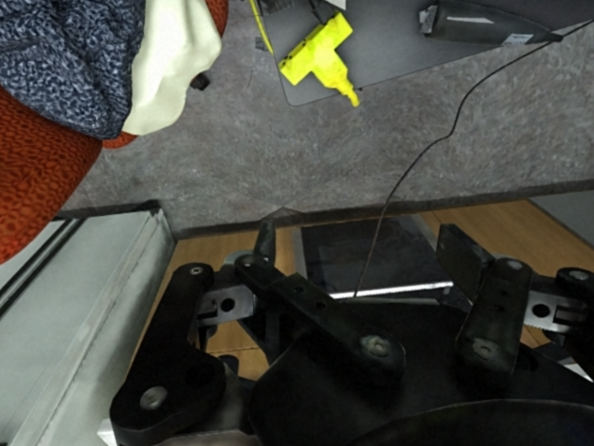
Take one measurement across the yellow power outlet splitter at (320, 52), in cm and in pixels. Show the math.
True size ≈ 9.0 cm
Endpoints: (305, 37), (348, 80)
Size in pixels = √((348 − 305)² + (80 − 37)²) = 61 px
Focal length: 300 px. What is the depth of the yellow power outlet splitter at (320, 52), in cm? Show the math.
Distance from the camera = focal length × true size ÷ size in pixels = 300 × 9.0 ÷ 61 = 44.3 cm
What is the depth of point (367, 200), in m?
1.52
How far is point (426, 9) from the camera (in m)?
0.43
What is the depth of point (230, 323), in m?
1.01
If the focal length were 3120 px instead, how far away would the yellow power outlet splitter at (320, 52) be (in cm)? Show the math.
Distance from the camera = focal length × true size ÷ size in pixels = 3120 × 9.0 ÷ 61 = 460.3 cm
